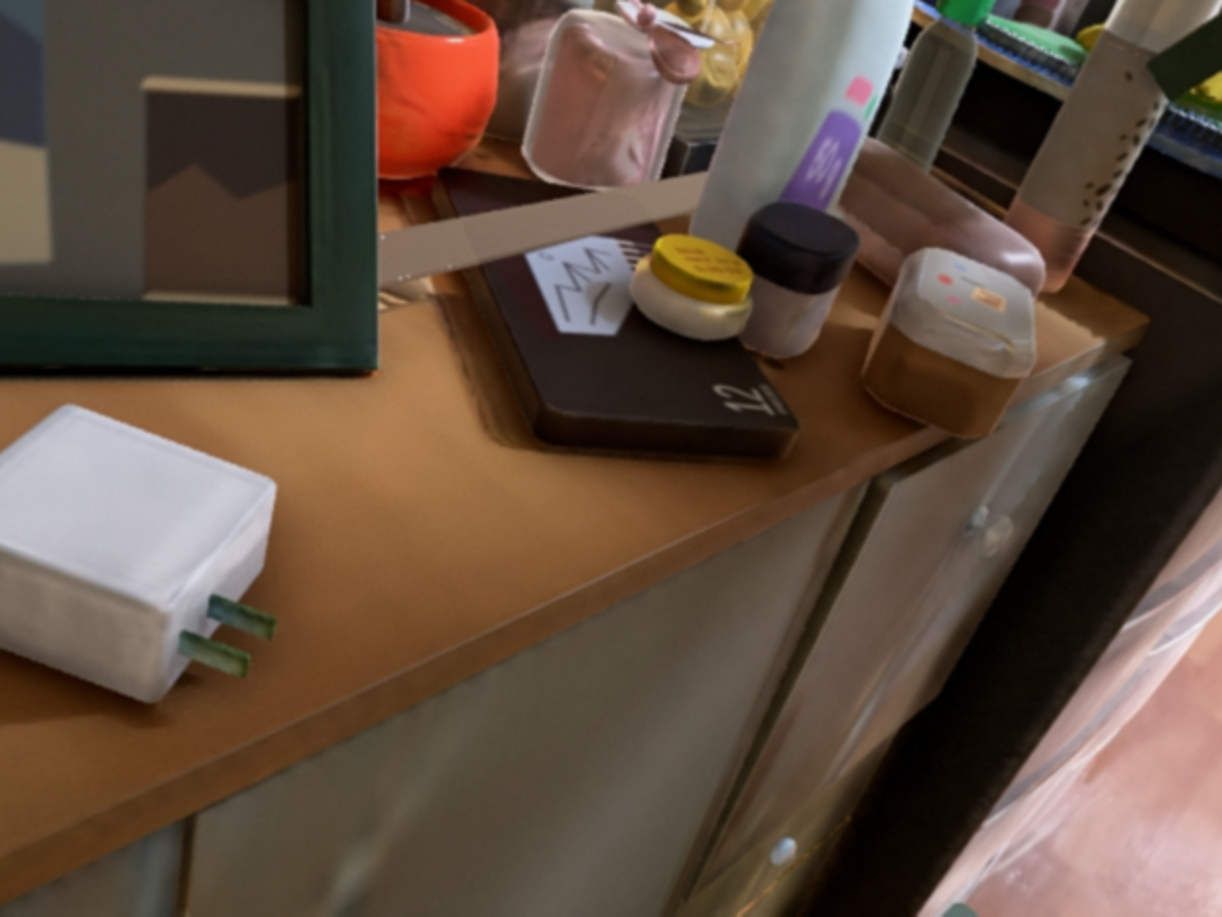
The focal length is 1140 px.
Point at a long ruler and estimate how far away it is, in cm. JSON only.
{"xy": [546, 229], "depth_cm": 47.6}
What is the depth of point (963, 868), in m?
0.948
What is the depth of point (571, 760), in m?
0.387
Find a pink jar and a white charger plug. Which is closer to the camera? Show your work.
Pink jar: pixel (583, 119), depth ≈ 53.4 cm
White charger plug: pixel (46, 583), depth ≈ 23.2 cm
Depths: 23.2 < 53.4
Closer: white charger plug
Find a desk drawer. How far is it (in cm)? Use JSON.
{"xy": [880, 579], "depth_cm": 52.2}
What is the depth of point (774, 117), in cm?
50.4
